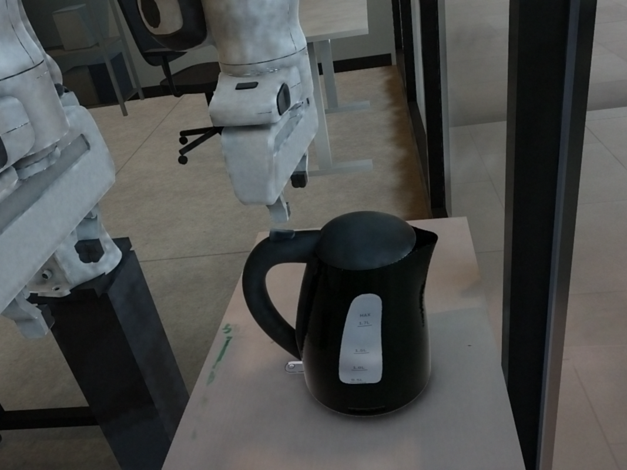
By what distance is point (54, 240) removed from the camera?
389mm

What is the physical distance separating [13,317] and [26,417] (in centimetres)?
147.0

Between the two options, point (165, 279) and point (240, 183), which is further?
point (165, 279)

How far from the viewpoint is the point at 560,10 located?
61.7 cm

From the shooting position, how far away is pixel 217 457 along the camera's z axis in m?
0.653

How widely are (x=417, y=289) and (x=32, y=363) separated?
186.3 cm

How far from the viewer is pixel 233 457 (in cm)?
65.0

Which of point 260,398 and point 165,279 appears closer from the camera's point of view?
point 260,398

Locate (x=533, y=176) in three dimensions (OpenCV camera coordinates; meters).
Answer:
(0.282, -0.075, 0.721)

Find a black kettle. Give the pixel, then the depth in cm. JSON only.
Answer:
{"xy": [381, 295], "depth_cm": 58.6}

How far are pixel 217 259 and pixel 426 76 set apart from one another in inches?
45.50

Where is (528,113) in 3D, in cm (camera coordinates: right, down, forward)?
(26.0, -14.8, 67.9)

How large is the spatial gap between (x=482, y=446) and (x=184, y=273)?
1.936 meters

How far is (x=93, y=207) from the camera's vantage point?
0.458 metres

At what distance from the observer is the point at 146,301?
1.146 m

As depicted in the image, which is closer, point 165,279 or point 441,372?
point 441,372

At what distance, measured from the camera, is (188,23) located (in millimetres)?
523

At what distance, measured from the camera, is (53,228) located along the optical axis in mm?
389
